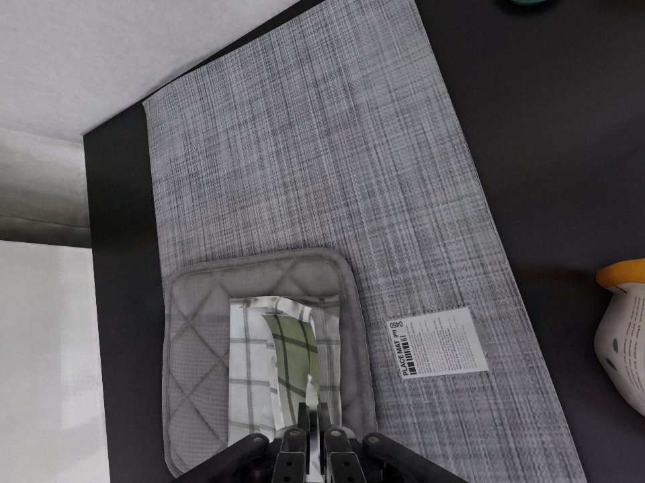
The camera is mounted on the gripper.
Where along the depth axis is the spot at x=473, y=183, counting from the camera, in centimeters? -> About 22.0 centimeters.
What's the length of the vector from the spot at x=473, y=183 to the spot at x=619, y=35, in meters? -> It comes to 0.138 meters.
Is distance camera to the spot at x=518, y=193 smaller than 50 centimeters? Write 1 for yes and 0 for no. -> 1
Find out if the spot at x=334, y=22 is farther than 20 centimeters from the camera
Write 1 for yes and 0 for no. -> 1
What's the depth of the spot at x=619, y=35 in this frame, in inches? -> 8.1 inches or so.
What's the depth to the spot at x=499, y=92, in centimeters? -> The spot at x=499, y=92 sits about 22.4 centimeters away.
